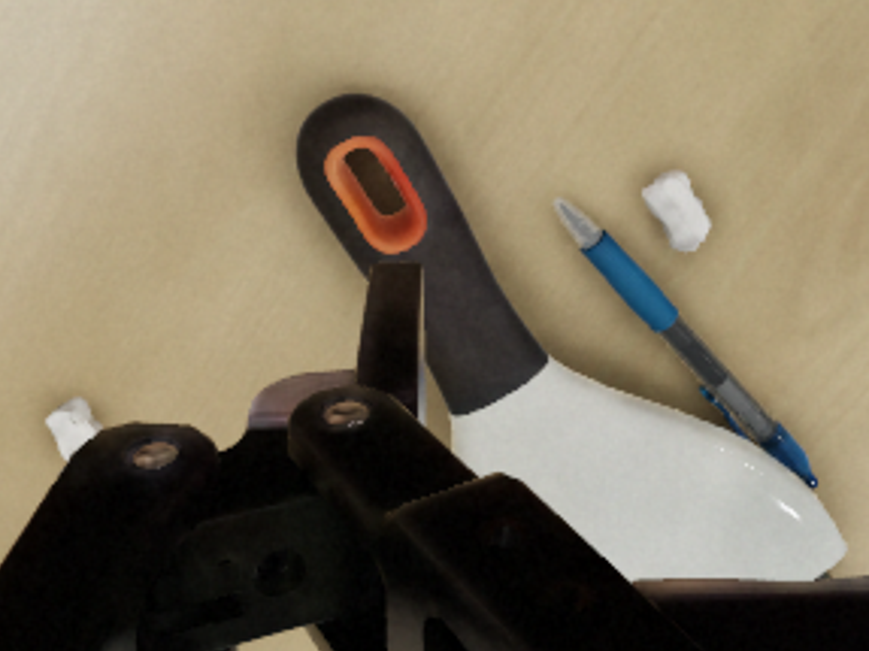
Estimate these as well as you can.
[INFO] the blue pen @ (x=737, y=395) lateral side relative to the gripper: right
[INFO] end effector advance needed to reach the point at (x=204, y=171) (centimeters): 19
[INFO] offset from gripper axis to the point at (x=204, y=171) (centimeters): left: 10, then down: 5
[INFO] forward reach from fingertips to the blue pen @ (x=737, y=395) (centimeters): 19
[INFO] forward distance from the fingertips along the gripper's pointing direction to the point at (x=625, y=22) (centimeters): 21
